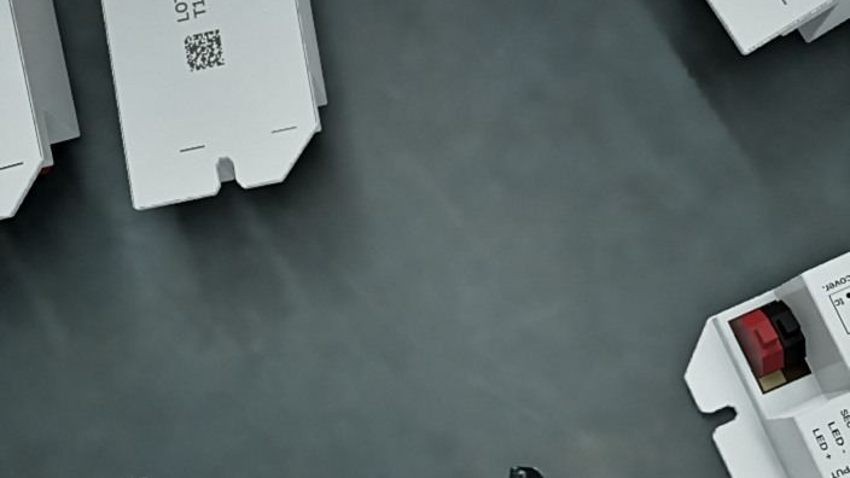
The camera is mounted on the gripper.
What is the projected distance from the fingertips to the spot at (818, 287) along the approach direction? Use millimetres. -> 55 mm
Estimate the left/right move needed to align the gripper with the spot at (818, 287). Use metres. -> 0.089 m right
